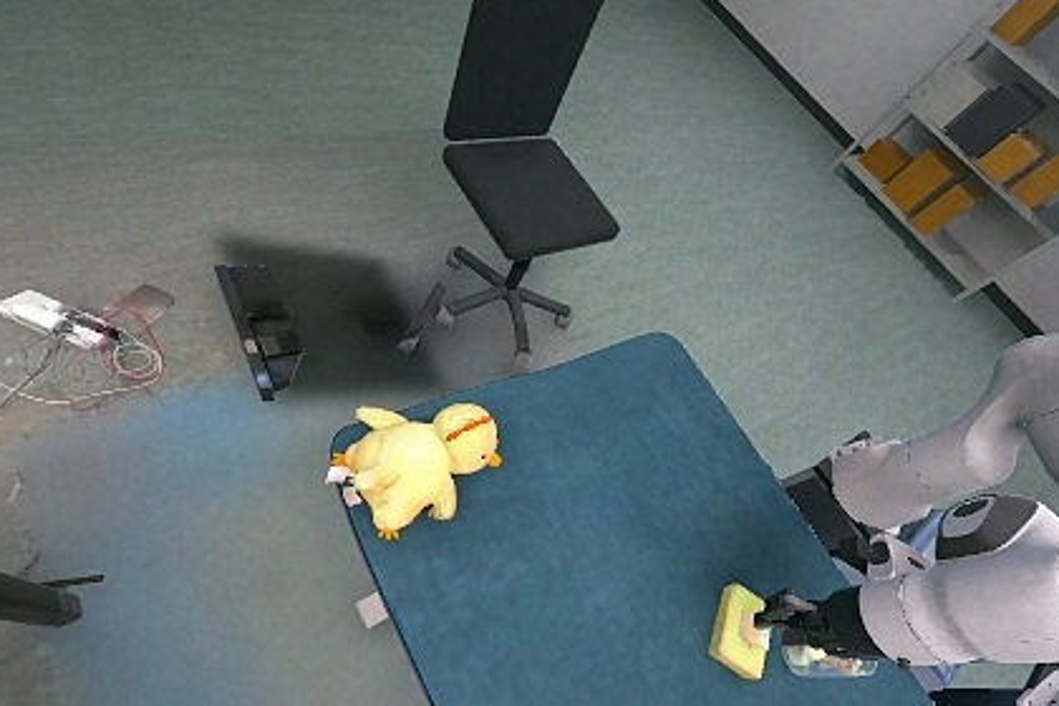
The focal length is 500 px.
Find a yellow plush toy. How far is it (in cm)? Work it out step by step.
Location: (387, 472)
Edge pixels: (365, 501), (463, 403)
Apparent size = sqrt((463 - 365)^2 + (501 - 403)^2) = 139 px
Actual size: about 17.9 cm
Depth = focal length * actual size / apparent size = 500 * 17.9 / 139 = 64.4 cm
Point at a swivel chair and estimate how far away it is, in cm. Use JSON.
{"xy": [525, 182], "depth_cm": 149.9}
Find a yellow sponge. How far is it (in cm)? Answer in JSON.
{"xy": [729, 656], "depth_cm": 69.5}
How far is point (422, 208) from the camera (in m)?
2.008
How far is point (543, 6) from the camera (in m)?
1.261
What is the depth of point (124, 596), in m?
1.124
